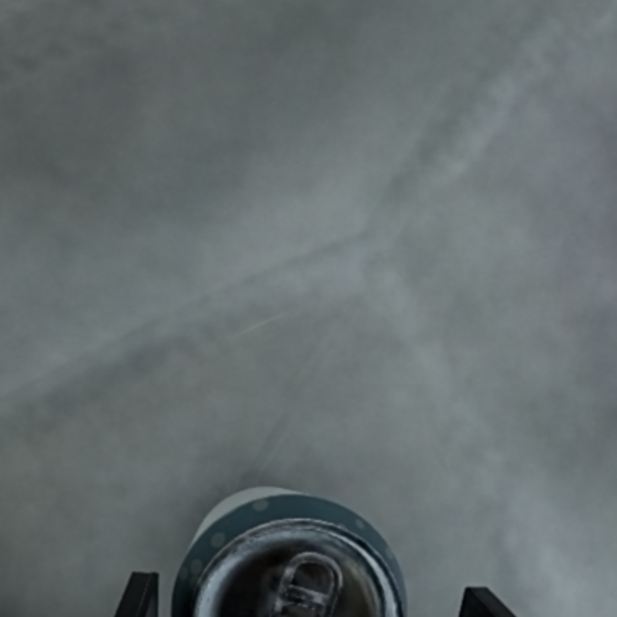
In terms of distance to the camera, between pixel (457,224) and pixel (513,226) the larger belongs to pixel (457,224).
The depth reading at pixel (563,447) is 0.21 meters.
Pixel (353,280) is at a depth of 0.28 meters.
